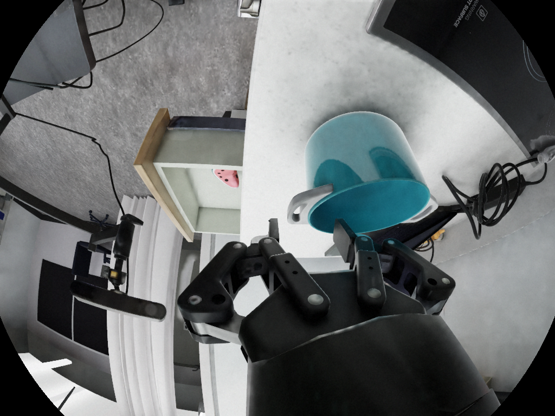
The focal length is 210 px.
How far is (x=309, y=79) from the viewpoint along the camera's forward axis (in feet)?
0.444

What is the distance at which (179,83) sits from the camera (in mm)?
910

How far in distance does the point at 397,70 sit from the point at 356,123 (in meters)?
0.059

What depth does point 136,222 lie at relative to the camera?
0.974ft

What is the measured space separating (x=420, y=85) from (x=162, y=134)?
1.365 feet

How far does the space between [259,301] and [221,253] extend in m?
0.669

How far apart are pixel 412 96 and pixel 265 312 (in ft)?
0.654

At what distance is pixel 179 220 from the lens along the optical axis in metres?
0.511

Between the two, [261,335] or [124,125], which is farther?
[124,125]

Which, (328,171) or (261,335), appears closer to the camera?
(261,335)

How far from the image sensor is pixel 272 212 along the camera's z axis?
359 millimetres

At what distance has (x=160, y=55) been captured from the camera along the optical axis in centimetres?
72.5

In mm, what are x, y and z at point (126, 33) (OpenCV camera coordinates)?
(-749, -864, 544)

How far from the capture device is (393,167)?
121 millimetres

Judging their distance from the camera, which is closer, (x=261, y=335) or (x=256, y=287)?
(x=261, y=335)

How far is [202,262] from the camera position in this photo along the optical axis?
722 mm

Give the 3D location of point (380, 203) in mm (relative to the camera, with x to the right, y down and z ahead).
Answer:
(118, -5, 216)
